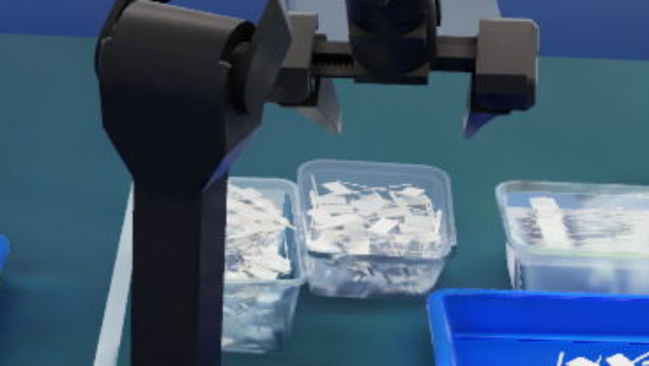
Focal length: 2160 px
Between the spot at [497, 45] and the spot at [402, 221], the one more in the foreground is the spot at [497, 45].
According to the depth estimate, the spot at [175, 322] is 1.12 metres from the camera.
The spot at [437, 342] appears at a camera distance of 1.55 metres.
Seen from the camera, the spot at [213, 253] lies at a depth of 1.12 metres.
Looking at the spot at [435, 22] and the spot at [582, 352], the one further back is the spot at [582, 352].
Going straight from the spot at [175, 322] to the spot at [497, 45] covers 0.37 metres.
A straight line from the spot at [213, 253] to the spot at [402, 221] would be 0.64 metres long.
